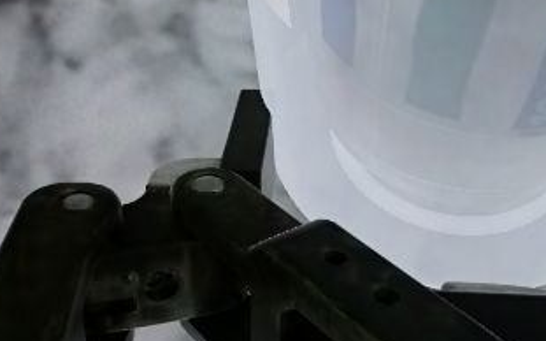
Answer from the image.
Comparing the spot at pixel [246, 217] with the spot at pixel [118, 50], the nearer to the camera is the spot at pixel [246, 217].
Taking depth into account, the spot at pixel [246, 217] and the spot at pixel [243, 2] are 135 mm apart.
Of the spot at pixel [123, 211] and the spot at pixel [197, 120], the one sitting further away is the spot at pixel [197, 120].
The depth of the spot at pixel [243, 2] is 229 mm.
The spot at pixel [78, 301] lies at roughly 94 mm from the camera.
